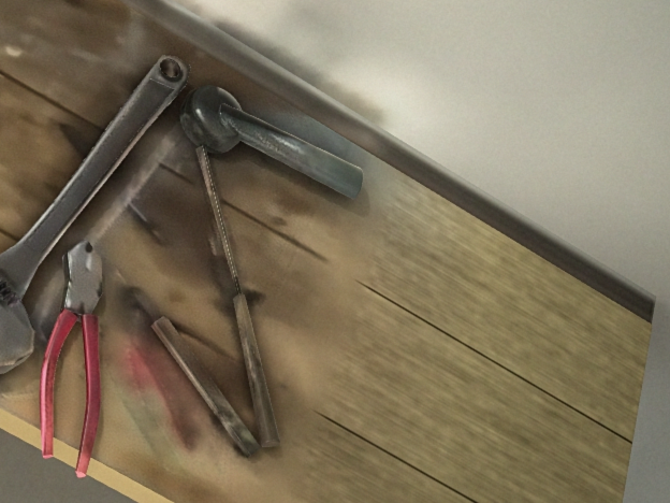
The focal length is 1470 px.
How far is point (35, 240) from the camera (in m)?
1.209
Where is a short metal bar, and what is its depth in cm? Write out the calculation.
Position in the image: (177, 349)
Edges: (157, 320), (254, 453)
Size in the image = √((254 − 157)² + (453 − 320)²) = 165 px
Real size ≈ 13.6 cm
Depth = focal length × real size / size in the image = 1470 × 13.6 / 165 = 121.2 cm
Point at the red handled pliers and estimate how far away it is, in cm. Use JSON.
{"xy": [77, 303], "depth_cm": 120.6}
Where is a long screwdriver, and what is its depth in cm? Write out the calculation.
Position in the image: (263, 428)
Edges: (199, 147), (271, 447)
Size in the image = √((271 − 199)² + (447 − 147)²) = 309 px
Real size ≈ 28.4 cm
Depth = focal length × real size / size in the image = 1470 × 28.4 / 309 = 135.1 cm
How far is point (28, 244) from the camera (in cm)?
120.4
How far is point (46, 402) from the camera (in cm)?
115.3
